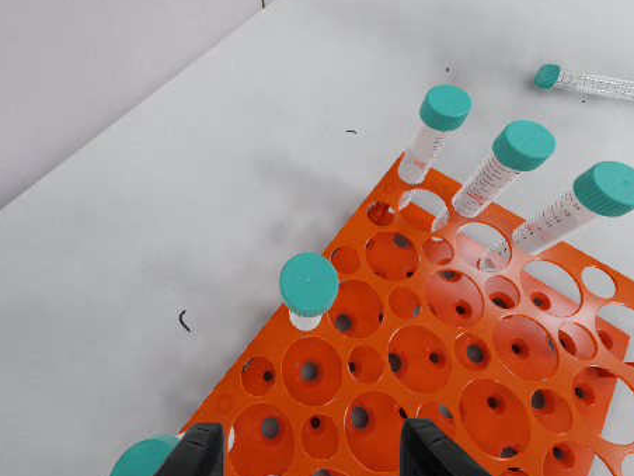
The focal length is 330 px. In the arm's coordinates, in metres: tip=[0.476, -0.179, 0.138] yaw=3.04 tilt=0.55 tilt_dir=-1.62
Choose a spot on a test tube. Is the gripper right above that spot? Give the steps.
Test tube: at (581, 83)
Spot straight below the gripper: (304, 414)
Gap right in the picture ≈ 0.261 m
Gap up in the picture ≈ 0.249 m
Picture right, in the arm's axes = (cos(yaw), sin(yaw)) = (cos(3.04), sin(3.04)) = (-0.995, 0.101)
Picture up, in the arm's axes = (-sin(yaw), cos(yaw)) = (-0.101, -0.995)
Move = gap right × picture right + gap up × picture up = 0.261 × (-0.995, 0.101) + 0.249 × (-0.101, -0.995) = (-0.285, -0.221) m
Goal = tip + move = (0.476, -0.179) + (-0.285, -0.221) = (0.191, -0.400) m
Distance to move = √((-0.285)² + (-0.221)²) = 0.361 m
Lined up (within 0.02 m)? 0.361 ≥ 0.02, so no
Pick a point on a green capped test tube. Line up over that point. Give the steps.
Green capped test tube: at (529, 238)
Spot straight below the gripper: (304, 414)
Gap right in the picture ≈ 0.120 m
Gap up in the picture ≈ 0.078 m
Picture right, in the arm's axes = (cos(yaw), sin(yaw)) = (cos(3.04), sin(3.04)) = (-0.995, 0.101)
Picture up, in the arm's axes = (-sin(yaw), cos(yaw)) = (-0.101, -0.995)
Move = gap right × picture right + gap up × picture up = 0.120 × (-0.995, 0.101) + 0.078 × (-0.101, -0.995) = (-0.127, -0.065) m
Goal = tip + move = (0.476, -0.179) + (-0.127, -0.065) = (0.349, -0.244) m
Distance to move = √((-0.127)² + (-0.065)²) = 0.143 m
Lined up already (within 0.02 m)? 0.143 ≥ 0.02, so no
